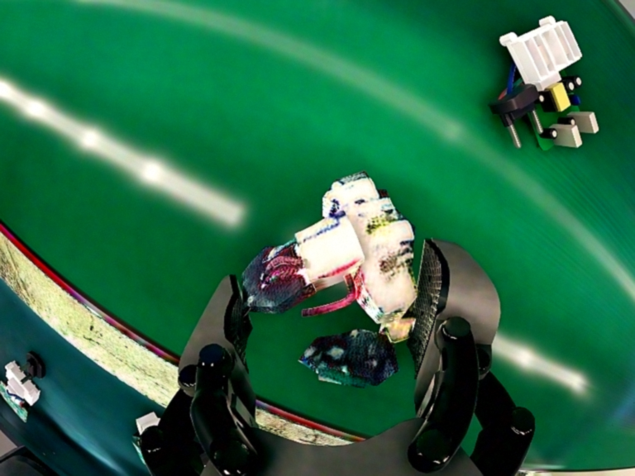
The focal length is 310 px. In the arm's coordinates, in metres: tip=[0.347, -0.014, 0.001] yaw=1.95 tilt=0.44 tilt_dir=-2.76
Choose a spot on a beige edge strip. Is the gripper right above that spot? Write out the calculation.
Beige edge strip: pixel (53, 303)
Going straight down, the gripper lands at: (328, 252)
Error right in the picture ≈ -0.211 m
Error up in the picture ≈ -0.025 m
Picture right, in the arm's axes = (cos(yaw), sin(yaw)) = (cos(1.95), sin(1.95)) = (-0.370, 0.929)
Picture up, in the arm's axes = (-sin(yaw), cos(yaw)) = (-0.929, -0.370)
Move = error right × picture right + error up × picture up = -0.211 × (-0.370, 0.929) + (-0.025) × (-0.929, -0.370) = (0.101, -0.187) m
New position = tip + move = (0.347, -0.014) + (0.101, -0.187) = (0.448, -0.201) m
Distance to move = √(0.101² + (-0.187)²) = 0.213 m
Lined up (within 0.02 m)? 0.213 ≥ 0.02, so no
